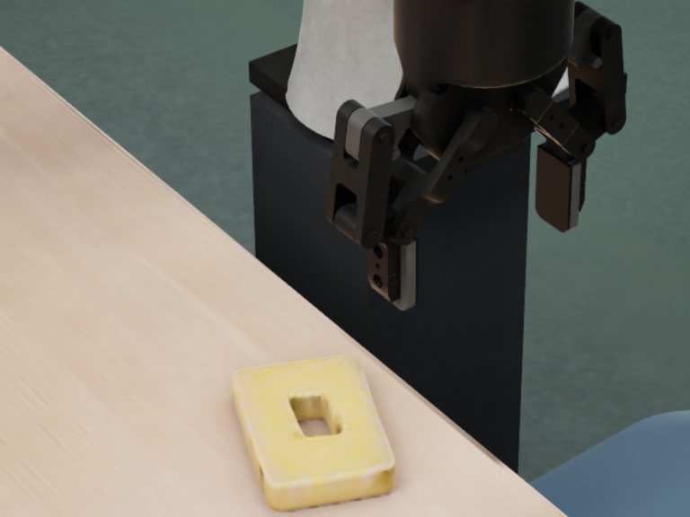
If I'm looking through this camera, how far away is pixel (281, 507)? In metres, please.
=> About 1.48 m from the camera.
The yellow sponge at pixel (326, 385) — depth? In metres, please.
=> Maybe 1.55 m.
Find the depth of pixel (367, 301). In metres, please.
=> Roughly 1.81 m from the viewpoint.
